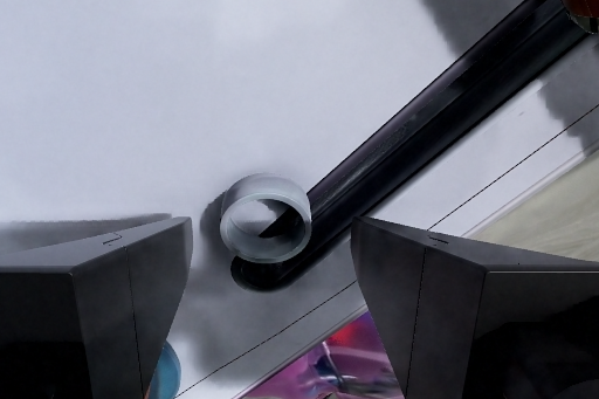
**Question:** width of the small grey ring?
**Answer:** About 26 millimetres.

